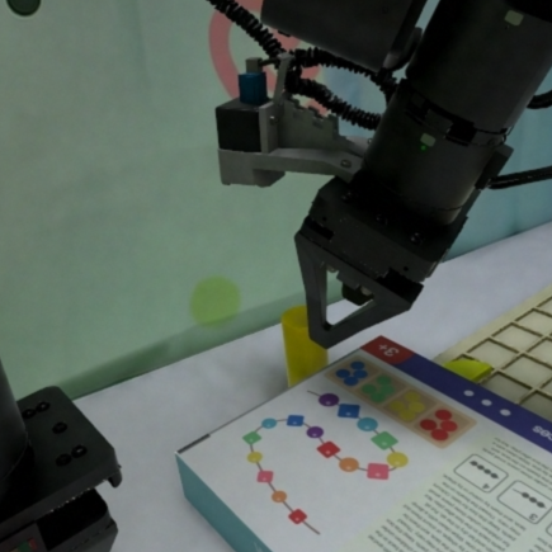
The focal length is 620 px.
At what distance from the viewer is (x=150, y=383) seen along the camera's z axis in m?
0.459

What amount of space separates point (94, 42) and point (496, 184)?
0.845 feet

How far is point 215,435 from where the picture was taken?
35.2 cm

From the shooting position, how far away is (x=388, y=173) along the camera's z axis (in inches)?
11.75

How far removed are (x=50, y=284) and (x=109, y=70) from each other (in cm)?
14.6

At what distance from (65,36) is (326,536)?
12.37 inches

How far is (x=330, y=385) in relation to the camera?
38.3 cm

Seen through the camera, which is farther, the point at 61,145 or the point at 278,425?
the point at 61,145

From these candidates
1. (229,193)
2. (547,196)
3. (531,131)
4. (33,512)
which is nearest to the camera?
(33,512)

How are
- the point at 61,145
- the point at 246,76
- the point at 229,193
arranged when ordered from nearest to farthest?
the point at 246,76
the point at 61,145
the point at 229,193

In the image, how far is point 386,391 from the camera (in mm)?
373

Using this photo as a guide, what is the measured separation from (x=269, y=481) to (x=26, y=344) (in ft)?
0.667

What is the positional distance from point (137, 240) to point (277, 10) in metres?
0.226

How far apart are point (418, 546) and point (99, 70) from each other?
328 mm

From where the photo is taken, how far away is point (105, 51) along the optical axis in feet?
1.301

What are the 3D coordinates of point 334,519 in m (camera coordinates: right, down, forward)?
(0.027, 0.113, 0.293)

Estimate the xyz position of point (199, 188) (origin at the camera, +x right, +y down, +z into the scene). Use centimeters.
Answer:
(-5.8, -6.7, 47.3)

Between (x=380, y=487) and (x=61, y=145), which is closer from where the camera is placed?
(x=380, y=487)

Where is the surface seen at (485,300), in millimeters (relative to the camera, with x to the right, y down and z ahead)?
(173, 20, 517)

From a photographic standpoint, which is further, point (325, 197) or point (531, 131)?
point (531, 131)

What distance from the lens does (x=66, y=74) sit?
0.380m

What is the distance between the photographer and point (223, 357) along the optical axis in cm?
48.1

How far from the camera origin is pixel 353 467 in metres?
0.320
